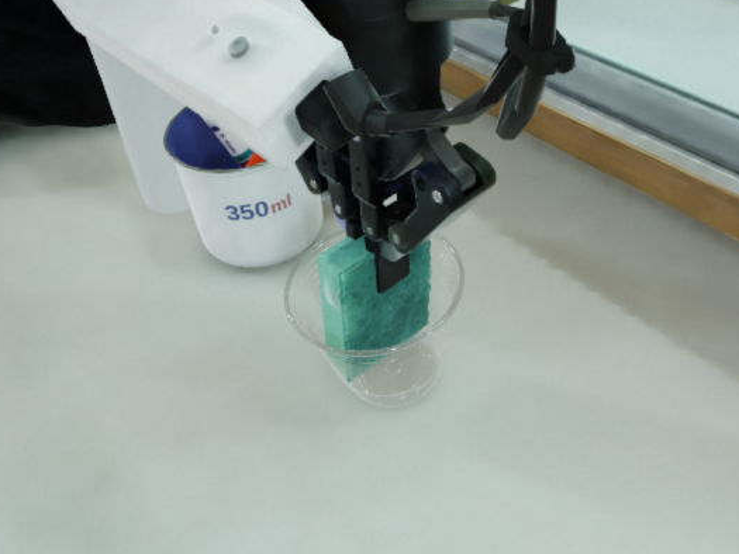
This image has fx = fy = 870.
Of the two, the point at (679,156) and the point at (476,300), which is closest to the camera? The point at (679,156)
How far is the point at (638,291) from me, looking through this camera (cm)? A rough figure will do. 54 centimetres
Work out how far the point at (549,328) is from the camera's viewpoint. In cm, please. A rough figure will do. 52 centimetres
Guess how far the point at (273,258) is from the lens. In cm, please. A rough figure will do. 58 centimetres
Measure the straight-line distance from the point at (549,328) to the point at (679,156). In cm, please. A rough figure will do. 13 centimetres
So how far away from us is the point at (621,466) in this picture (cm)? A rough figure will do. 45 centimetres
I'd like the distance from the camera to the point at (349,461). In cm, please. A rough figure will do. 47 centimetres
